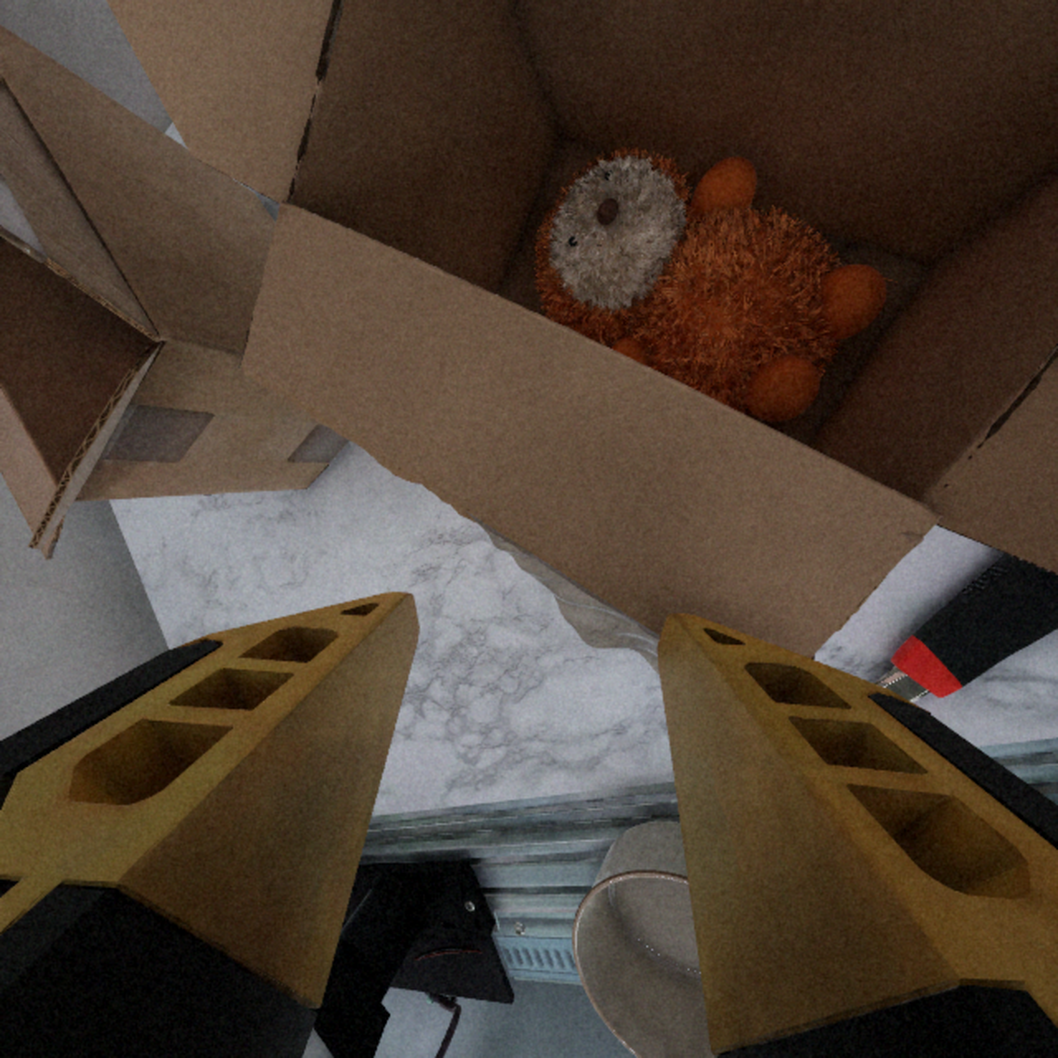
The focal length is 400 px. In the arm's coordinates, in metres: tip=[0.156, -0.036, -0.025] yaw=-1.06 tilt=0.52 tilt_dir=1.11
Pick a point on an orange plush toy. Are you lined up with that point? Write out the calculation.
Orange plush toy: at (638, 237)
Spot straight below the gripper: (578, 576)
Gap right in the picture ≈ -0.003 m
Gap up in the picture ≈ 0.139 m
Picture right, in the arm's axes = (cos(yaw), sin(yaw)) = (cos(-1.06), sin(-1.06)) = (0.489, -0.872)
Picture up, in the arm's axes = (-sin(yaw), cos(yaw)) = (0.872, 0.489)
Move = gap right * picture right + gap up * picture up = -0.003 * (0.489, -0.872) + 0.139 * (0.872, 0.489) = (0.120, 0.071) m
Target = tip + move = (0.156, -0.036) + (0.120, 0.071) = (0.276, 0.035) m
Distance to move = sqrt(0.120^2 + 0.071^2) = 0.139 m
Lined up (within 0.02 m)? 0.139 >= 0.02, so no
